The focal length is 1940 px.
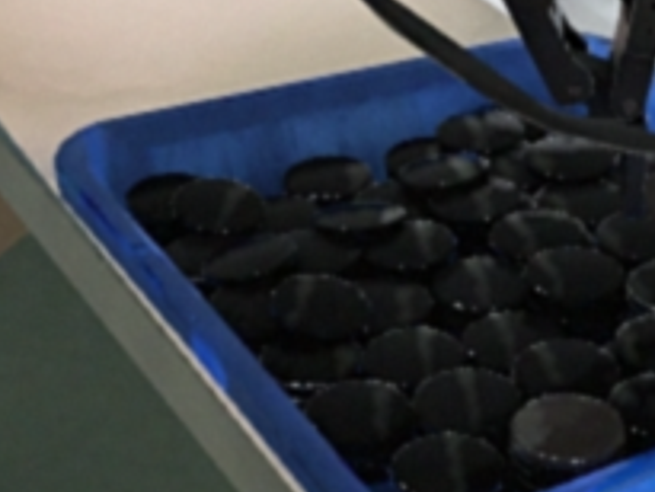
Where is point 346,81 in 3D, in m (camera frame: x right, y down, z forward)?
(0.008, -0.069, 0.824)

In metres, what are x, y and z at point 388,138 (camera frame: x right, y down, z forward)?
(0.026, -0.046, 0.833)

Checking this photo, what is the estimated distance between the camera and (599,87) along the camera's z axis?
2.120 feet

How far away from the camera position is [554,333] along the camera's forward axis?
68.9cm

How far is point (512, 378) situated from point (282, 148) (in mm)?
201

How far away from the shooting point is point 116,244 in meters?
0.722

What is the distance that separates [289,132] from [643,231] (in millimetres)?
168

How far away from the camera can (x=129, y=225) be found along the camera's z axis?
2.369ft

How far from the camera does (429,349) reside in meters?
0.684

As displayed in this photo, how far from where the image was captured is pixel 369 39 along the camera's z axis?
37.41 inches

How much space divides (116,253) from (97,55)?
0.246m

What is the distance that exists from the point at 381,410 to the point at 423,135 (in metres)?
0.212

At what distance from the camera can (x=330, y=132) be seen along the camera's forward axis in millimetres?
824

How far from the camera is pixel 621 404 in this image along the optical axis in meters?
0.636
